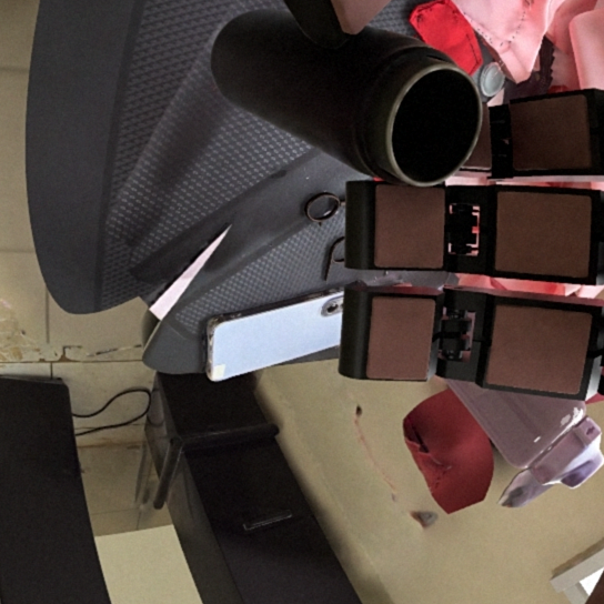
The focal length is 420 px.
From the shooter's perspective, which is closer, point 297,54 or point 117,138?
point 297,54

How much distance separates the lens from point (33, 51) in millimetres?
170

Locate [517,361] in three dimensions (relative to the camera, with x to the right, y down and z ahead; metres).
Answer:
(0.062, 0.018, 0.111)

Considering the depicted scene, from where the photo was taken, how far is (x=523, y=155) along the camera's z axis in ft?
0.410

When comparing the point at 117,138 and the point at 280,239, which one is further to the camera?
the point at 280,239

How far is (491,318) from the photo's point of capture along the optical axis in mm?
116

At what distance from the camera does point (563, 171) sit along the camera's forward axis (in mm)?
116

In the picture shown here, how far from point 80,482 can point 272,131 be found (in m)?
1.174

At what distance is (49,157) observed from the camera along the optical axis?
216mm

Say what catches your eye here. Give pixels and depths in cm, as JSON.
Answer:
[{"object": "black thread spool", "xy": [406, 130], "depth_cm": 12.6}, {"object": "pale pink scrap", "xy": [174, 290], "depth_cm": 33.2}, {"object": "smartphone", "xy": [235, 350], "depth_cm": 40.6}]

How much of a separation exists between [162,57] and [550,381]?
0.813ft

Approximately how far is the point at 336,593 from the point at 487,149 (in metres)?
1.254

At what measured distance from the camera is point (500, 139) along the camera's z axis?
139 millimetres

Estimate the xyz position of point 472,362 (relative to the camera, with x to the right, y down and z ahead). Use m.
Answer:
(0.053, 0.019, 0.124)

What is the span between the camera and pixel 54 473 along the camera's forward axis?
3.298 ft

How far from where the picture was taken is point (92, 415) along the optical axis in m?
1.407

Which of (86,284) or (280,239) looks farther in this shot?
(280,239)

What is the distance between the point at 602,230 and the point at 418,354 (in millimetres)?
68
